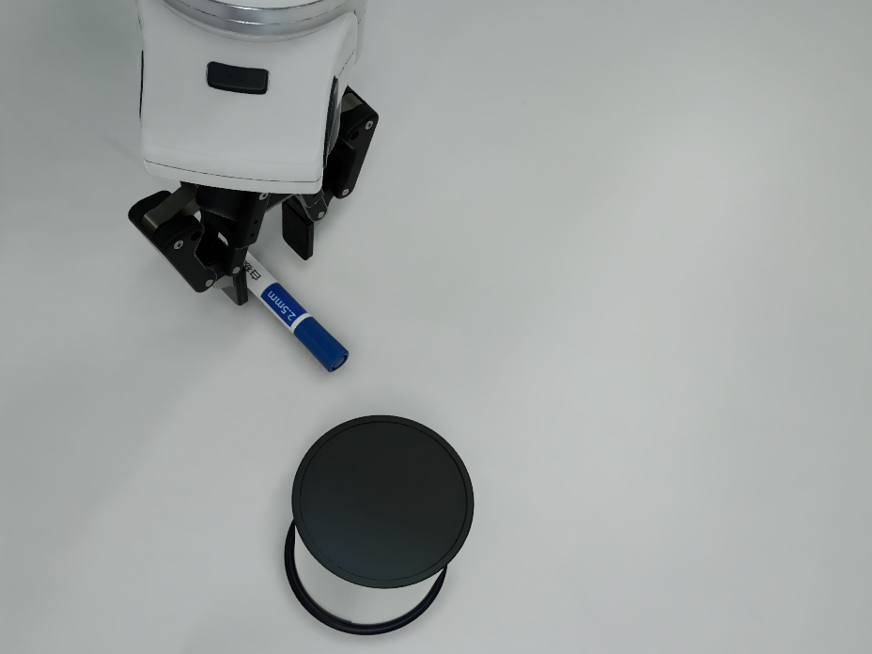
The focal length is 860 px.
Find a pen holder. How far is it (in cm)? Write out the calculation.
Position in the image: (369, 493)
Edge pixels: (293, 484), (449, 562)
Apparent size = sqrt((449 - 293)**2 + (562 - 484)**2) = 174 px
Real size ~ 7.9 cm
Distance = focal length * real size / apparent size = 860 * 7.9 / 174 = 39.0 cm
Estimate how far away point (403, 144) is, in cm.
60.4
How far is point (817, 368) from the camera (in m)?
0.600
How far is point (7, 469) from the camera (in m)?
0.464
